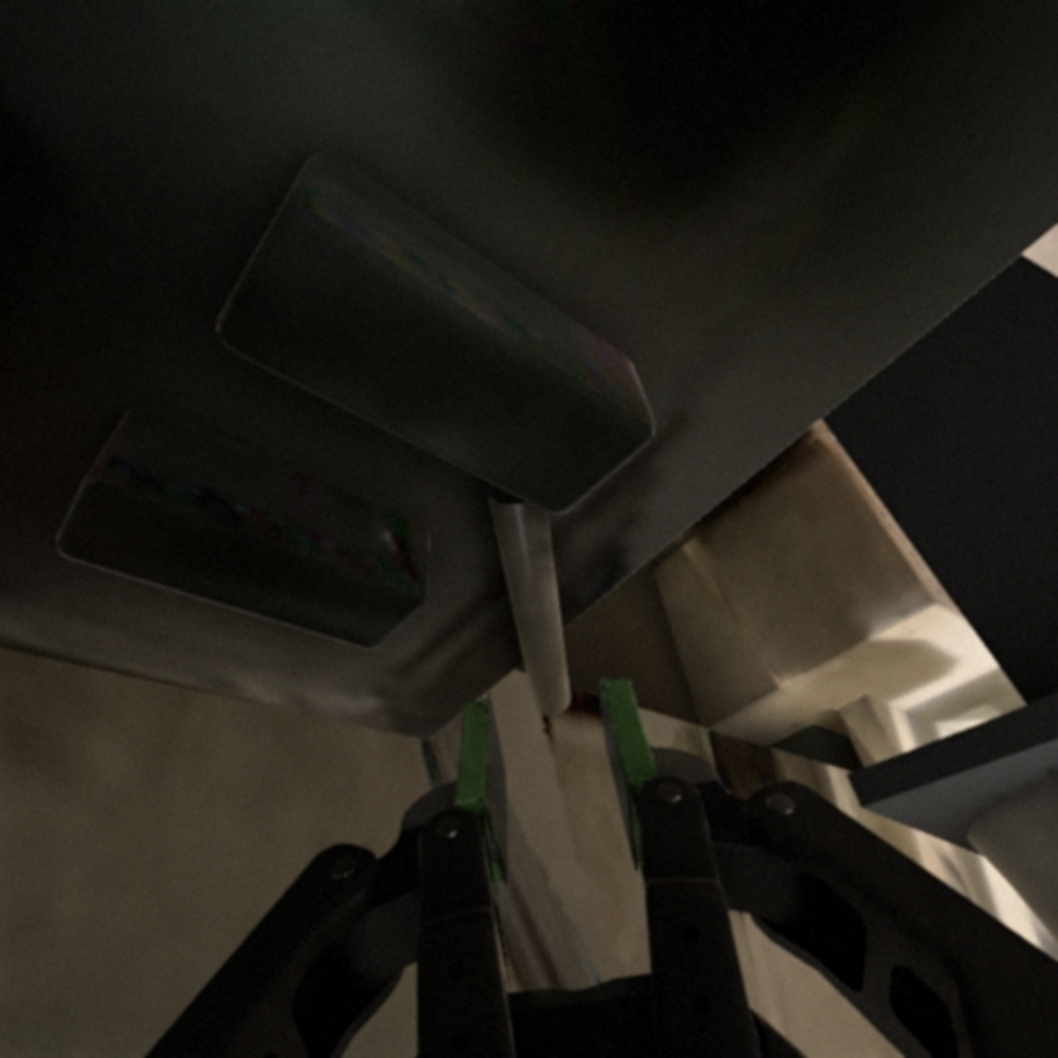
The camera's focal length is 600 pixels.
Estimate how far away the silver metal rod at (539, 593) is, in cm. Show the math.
Physical size ≈ 1.3 cm
Edge pixels: (511, 600), (556, 590)
Size in the image = √((556 − 511)² + (600 − 590)²) = 46 px
Distance = focal length × physical size ÷ size in the image = 600 × 1.3 ÷ 46 = 17.0 cm
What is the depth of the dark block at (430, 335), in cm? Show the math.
Physical size ≈ 7.3 cm
Edge pixels: (261, 240), (637, 452)
Size in the image = √((637 − 261)² + (452 − 240)²) = 432 px
Distance = focal length × physical size ÷ size in the image = 600 × 7.3 ÷ 432 = 10.1 cm
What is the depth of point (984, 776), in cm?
20.3
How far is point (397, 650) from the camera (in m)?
0.208
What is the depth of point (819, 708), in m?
1.044
